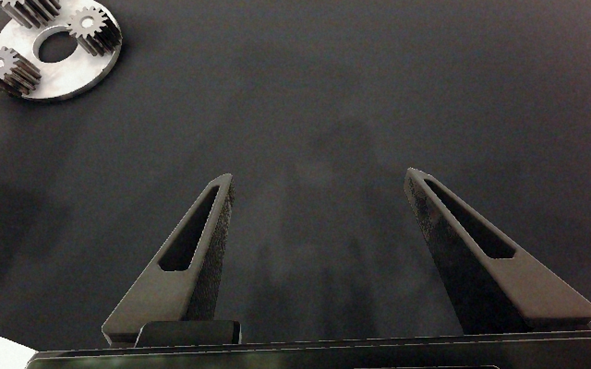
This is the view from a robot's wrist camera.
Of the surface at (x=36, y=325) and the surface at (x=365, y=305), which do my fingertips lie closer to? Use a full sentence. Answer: Of the surface at (x=36, y=325) and the surface at (x=365, y=305), the fingers are closer to the surface at (x=365, y=305).
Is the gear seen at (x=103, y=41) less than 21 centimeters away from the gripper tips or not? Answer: no
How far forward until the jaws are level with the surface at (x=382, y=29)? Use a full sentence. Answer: To be level with the surface at (x=382, y=29), the gripper must still advance 26.6 centimeters.
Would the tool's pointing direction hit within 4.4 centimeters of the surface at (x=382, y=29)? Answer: no
